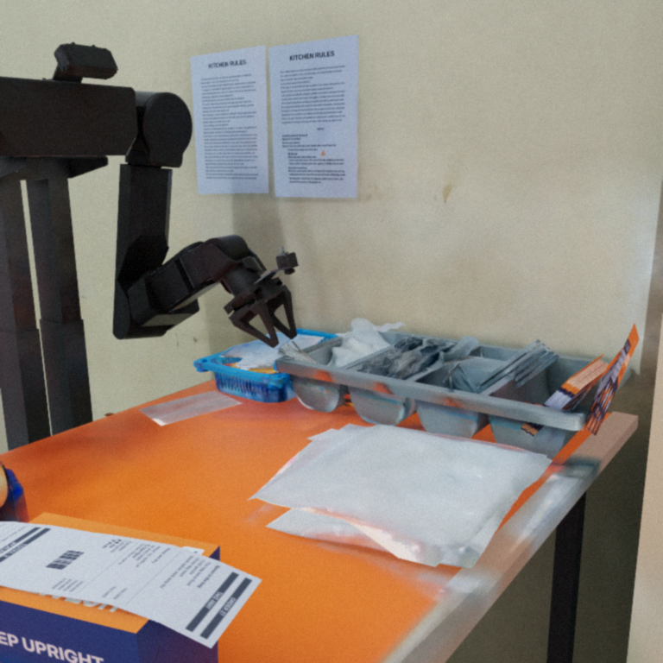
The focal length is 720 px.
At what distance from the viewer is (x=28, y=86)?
1096mm

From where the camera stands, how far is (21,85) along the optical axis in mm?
1087

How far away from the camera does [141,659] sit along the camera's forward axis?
1.548ft

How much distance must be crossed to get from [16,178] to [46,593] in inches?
36.44

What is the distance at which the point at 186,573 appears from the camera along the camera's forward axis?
526mm

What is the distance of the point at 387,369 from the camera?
3.790 ft

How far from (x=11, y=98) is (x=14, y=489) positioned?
60.5 cm

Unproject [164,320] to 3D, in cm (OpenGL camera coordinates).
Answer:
(-31.9, 2.1, -136.8)

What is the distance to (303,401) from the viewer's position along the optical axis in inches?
47.74

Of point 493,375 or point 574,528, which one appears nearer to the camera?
point 493,375

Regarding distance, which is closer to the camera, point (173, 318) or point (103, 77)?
point (103, 77)

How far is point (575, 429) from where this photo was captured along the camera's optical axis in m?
0.92

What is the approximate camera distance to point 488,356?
1261mm

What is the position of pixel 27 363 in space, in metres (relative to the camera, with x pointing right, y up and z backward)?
(-0.549, -0.057, -1.295)

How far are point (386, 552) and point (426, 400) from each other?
323mm

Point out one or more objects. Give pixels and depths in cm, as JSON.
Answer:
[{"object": "blue plastic basket", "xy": [264, 388], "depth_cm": 123.3}, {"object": "white paper receipt", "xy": [179, 589], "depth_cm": 50.9}, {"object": "clear plastic bag", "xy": [161, 415], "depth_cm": 117.9}]

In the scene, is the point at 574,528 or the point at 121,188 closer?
the point at 574,528

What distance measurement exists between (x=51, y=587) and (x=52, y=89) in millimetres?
871
